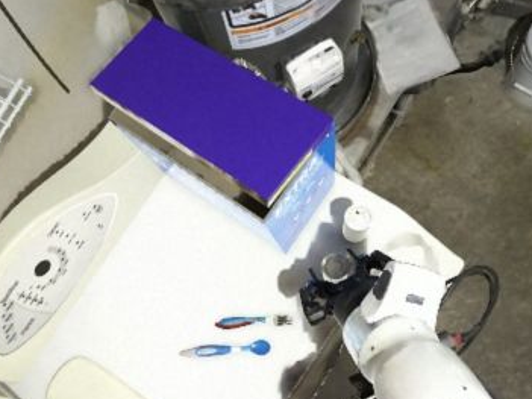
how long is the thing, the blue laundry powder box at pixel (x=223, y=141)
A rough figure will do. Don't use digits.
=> Thirty-seven centimetres
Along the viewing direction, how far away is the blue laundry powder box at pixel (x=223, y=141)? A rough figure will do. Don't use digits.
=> Fifty-two centimetres
